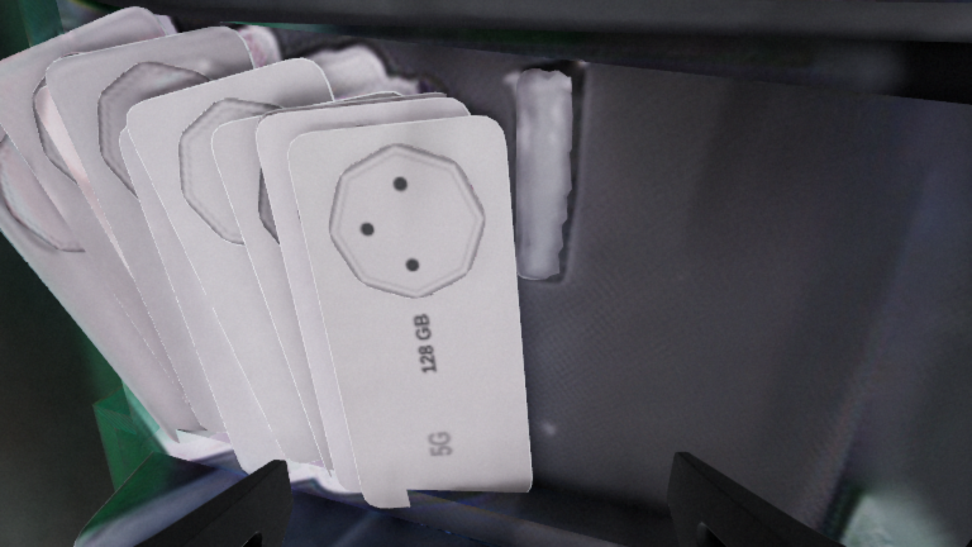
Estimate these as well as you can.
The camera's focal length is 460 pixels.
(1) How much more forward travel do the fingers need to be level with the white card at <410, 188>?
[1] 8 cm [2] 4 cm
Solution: 1
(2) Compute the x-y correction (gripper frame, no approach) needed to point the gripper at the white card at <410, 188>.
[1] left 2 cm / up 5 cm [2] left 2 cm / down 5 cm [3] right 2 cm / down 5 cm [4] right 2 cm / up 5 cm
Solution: 1
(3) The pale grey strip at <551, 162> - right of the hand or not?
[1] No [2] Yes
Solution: 2
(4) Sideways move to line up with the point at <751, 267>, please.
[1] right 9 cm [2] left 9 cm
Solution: 1
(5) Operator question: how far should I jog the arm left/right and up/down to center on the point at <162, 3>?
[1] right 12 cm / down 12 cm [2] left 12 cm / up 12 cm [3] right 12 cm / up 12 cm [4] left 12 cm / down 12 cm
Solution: 2
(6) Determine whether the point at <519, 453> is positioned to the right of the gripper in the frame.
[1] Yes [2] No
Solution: 1
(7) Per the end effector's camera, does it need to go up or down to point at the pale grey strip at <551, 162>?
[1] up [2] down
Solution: 1
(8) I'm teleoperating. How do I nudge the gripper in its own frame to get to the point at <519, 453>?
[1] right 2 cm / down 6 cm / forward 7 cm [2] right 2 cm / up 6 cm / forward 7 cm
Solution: 1
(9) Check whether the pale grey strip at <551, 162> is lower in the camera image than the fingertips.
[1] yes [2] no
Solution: 2
